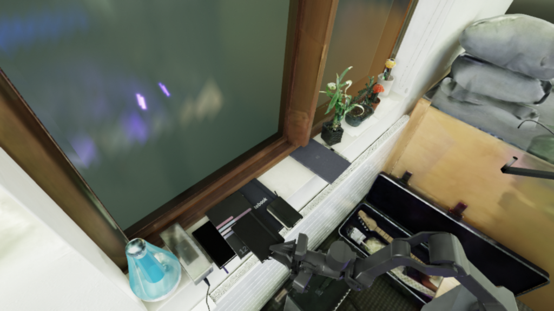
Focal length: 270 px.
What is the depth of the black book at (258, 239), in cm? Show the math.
Real size ≈ 9.5 cm
Edges: (249, 249), (272, 227)
Size in pixels = sqrt((272 - 249)^2 + (249 - 227)^2) = 32 px
Depth = focal length * real size / size in pixels = 270 * 9.5 / 32 = 80.2 cm
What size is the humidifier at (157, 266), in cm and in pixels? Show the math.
Real size ≈ 12.8 cm
Edges: (128, 270), (180, 264)
Size in pixels = sqrt((180 - 128)^2 + (270 - 264)^2) = 52 px
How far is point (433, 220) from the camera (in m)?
1.815
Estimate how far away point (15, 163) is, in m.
0.404
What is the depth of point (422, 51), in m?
1.269
